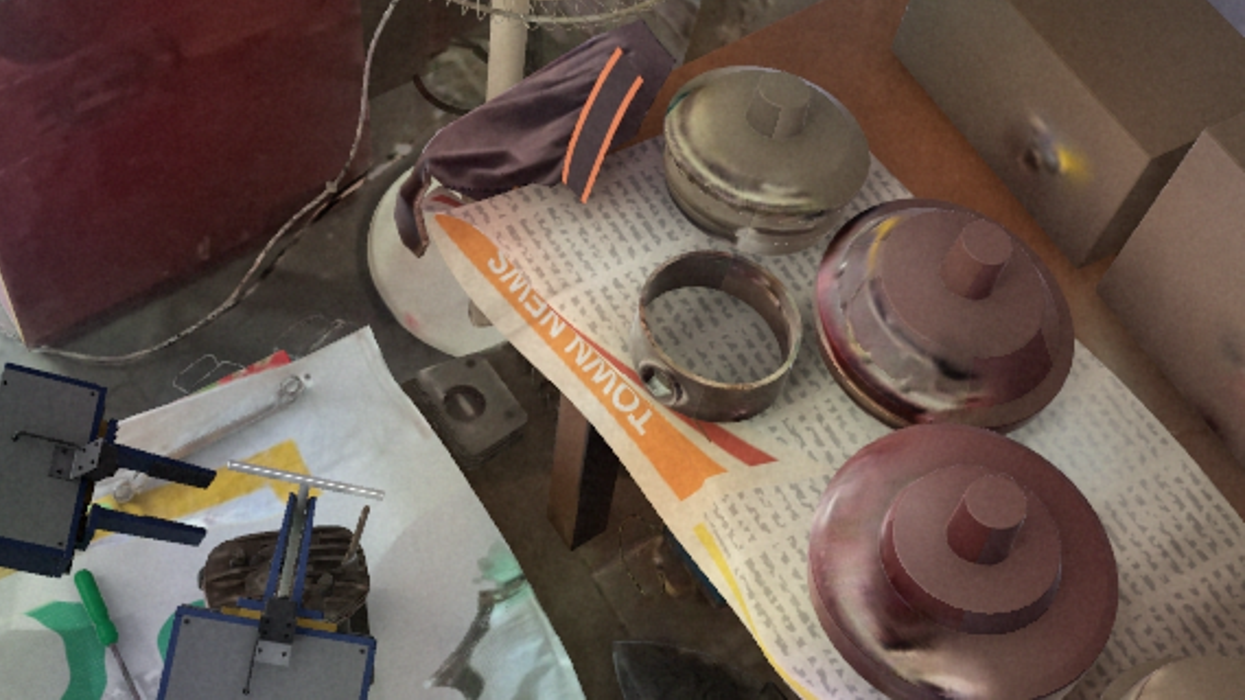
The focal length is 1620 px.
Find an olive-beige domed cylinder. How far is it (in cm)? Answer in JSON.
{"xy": [720, 173], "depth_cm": 126.3}
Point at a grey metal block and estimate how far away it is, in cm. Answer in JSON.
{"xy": [460, 383], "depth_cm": 189.4}
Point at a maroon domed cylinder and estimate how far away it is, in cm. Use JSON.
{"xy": [906, 346], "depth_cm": 119.0}
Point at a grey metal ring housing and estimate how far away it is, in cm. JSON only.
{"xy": [775, 311], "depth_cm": 126.9}
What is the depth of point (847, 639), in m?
1.075
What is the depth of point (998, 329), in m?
1.190
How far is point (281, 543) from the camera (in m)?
1.256
